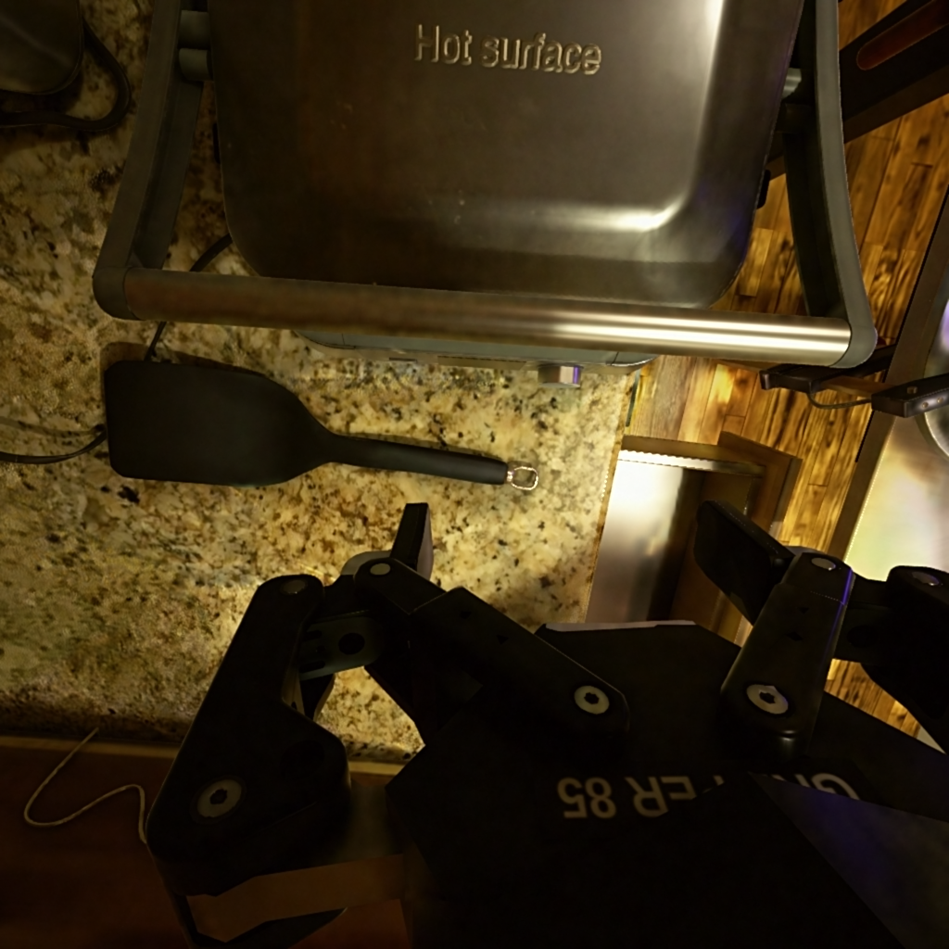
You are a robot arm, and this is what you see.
Input: To get the sandwich maker at (603, 153) straight ahead of the gripper, up or down in its camera view?
Output: Up
Input: Would you say point (352, 331) is left or right of the gripper?
Output: Left
Input: Which is closest to the gripper fingers — point (111, 157) or the black spatula at (224, 435)?
Output: The black spatula at (224, 435)
Input: Suppose you drive the end effector forward by 16 cm. Would you still come up short of the sandwich maker at (603, 153)? Yes or no?
Output: No
Input: What move in the plane at right angles to the fingers makes the tool tip face point (95, 535) head-on, in centimeters?
Output: Left by 35.7 cm / down by 13.3 cm
